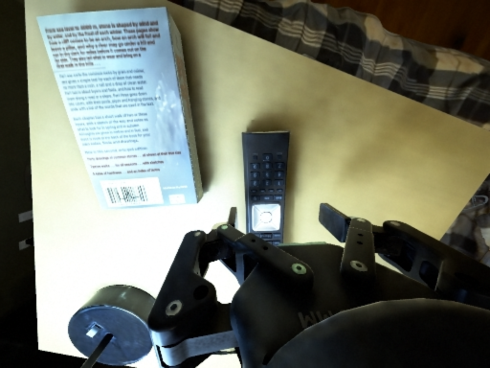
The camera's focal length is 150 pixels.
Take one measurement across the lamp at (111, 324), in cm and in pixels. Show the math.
Real size ≈ 12.4 cm
Edges: (111, 285), (111, 365)
Apparent size = 365 − 285 = 80 px
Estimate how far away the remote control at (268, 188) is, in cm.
16.8
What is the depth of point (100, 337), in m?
0.209
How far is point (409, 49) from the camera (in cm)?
50.4
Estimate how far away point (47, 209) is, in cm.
19.1
